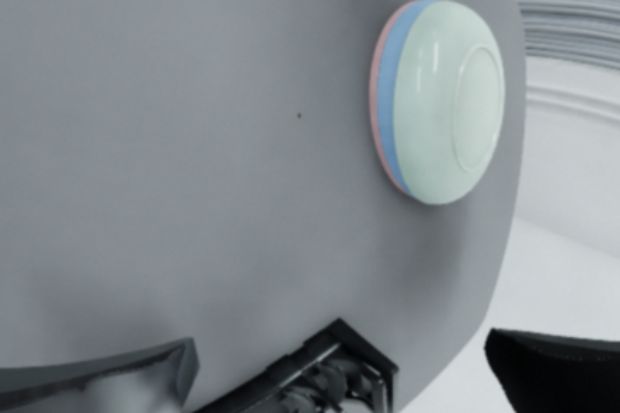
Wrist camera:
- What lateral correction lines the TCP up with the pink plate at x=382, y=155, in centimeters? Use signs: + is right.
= +4.5
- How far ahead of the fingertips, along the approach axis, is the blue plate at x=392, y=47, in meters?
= 0.133
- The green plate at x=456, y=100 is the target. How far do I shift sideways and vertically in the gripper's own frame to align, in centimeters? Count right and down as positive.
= [+9.6, -9.9]
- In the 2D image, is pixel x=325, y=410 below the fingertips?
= yes
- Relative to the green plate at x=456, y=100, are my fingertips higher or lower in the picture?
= lower
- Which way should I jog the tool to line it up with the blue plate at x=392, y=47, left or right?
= right
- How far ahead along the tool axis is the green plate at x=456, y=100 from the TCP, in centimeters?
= 13.3
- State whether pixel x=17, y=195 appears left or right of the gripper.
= left
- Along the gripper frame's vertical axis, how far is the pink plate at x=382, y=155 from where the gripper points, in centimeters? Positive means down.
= -5.6
